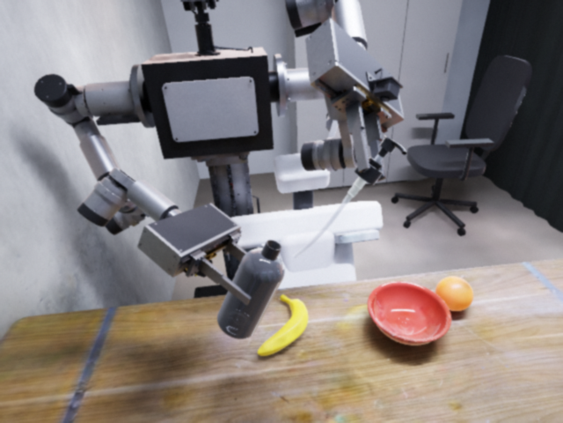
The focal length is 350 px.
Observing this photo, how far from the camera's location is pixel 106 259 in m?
1.31

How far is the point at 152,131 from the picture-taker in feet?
6.82

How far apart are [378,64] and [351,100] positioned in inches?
4.16

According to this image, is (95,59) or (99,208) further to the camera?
(95,59)

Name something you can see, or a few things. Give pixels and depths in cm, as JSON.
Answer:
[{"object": "orange ball", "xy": [454, 295], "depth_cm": 73.8}, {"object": "dark grey bottle", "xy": [255, 269], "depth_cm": 50.3}, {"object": "red bowl", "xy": [397, 311], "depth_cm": 77.3}, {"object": "yellow banana", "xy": [301, 323], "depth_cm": 72.6}]

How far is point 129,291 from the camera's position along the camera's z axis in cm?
148.7

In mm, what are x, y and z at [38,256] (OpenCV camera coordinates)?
(-651, 121, 928)

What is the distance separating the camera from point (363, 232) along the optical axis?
1119 mm

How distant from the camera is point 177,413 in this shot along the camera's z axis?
0.61 meters

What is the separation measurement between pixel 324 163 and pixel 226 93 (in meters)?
0.31

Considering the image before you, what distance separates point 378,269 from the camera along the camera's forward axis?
219.9 cm

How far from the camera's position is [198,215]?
23.56 inches

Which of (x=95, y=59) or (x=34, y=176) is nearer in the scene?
(x=34, y=176)

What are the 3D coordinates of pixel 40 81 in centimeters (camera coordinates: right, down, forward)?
(-57.0, -30.6, 81.8)

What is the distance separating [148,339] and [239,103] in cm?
57.8

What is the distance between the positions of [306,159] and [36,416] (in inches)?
27.12

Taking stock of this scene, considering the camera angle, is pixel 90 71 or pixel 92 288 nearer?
pixel 92 288

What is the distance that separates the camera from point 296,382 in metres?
0.65
